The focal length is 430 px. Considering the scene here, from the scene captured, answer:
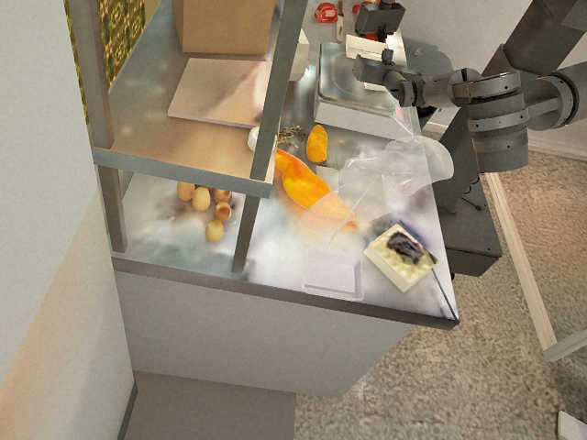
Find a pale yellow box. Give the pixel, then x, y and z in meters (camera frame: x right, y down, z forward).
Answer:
(400, 269), at (0.247, 0.113, 0.995)

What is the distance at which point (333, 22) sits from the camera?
174.4 cm

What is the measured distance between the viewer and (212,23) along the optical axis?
85.4cm

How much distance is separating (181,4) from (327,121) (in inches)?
22.65

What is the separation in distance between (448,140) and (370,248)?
0.789 meters

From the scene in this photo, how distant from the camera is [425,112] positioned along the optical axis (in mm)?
2283

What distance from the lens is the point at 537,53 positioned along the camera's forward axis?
49.41 inches

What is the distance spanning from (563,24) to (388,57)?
44.1cm

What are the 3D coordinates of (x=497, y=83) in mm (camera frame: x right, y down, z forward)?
(308, -206, 652)

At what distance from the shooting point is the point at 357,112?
1.264 meters

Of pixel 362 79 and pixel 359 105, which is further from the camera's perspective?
pixel 359 105

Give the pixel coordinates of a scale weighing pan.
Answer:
[335, 79]

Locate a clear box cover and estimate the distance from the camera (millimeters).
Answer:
(320, 277), 976 millimeters

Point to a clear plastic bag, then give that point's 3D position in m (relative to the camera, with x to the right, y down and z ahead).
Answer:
(317,226), at (0.057, 0.016, 1.013)

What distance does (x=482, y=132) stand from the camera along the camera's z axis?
688 mm

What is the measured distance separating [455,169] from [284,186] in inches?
32.03

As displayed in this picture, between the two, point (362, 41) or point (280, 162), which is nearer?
point (280, 162)

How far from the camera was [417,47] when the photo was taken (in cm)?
223.5

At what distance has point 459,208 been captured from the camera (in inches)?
71.27

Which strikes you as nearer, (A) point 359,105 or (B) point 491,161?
(B) point 491,161

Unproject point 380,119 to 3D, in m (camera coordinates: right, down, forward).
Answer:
(0.257, -0.298, 1.279)
